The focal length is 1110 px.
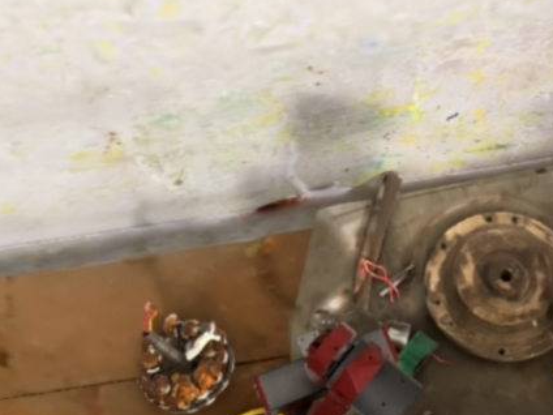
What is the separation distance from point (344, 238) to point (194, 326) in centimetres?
26.4

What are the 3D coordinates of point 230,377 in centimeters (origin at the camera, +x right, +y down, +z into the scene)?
(-6.5, 24.0, 156.5)

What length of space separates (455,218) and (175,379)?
0.474 meters

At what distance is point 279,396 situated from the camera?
122.0 centimetres

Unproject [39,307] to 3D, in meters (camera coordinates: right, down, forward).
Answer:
(-0.348, 0.147, 1.633)

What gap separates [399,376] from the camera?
3.485ft

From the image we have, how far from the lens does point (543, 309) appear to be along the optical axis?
1.525 m

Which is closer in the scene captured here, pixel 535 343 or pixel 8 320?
pixel 535 343

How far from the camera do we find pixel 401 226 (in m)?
1.641

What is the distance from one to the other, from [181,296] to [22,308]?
236 millimetres

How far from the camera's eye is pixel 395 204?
5.435ft

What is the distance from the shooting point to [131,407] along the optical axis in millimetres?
1558

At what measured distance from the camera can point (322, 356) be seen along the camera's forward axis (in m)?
1.065

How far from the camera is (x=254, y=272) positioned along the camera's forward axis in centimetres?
163.0

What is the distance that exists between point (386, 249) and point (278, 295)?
0.173 metres

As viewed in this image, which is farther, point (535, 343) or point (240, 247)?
point (240, 247)
